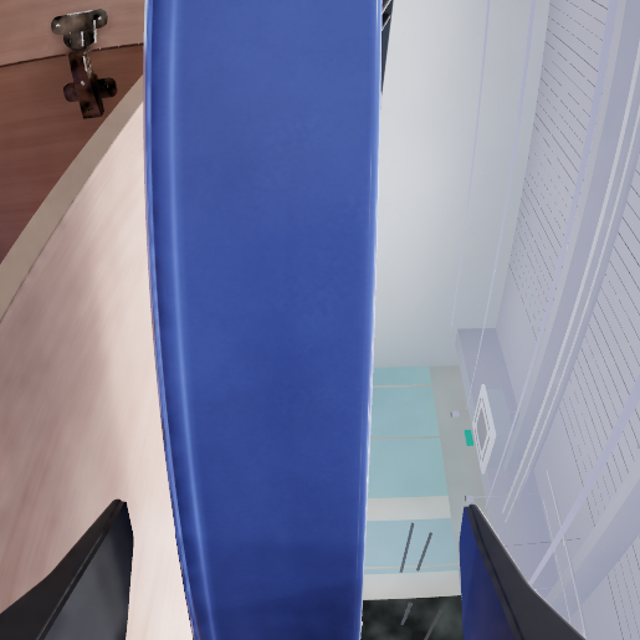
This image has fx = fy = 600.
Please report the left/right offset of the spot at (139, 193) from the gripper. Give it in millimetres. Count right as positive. -118
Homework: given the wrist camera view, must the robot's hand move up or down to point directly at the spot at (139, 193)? up
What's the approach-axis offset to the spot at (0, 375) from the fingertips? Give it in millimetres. 79
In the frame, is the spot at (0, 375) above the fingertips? yes
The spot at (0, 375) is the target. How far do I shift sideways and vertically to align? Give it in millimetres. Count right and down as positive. -117, -1
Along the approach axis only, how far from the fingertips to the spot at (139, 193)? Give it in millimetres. 267
